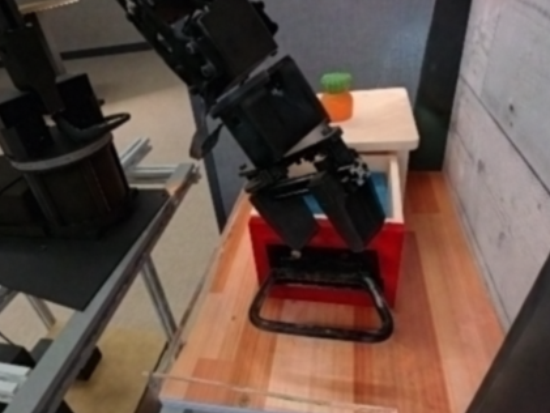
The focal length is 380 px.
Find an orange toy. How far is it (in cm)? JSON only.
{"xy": [336, 93], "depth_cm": 39.3}
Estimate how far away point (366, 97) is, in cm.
45.8
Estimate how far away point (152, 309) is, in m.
1.096
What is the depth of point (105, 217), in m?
0.370
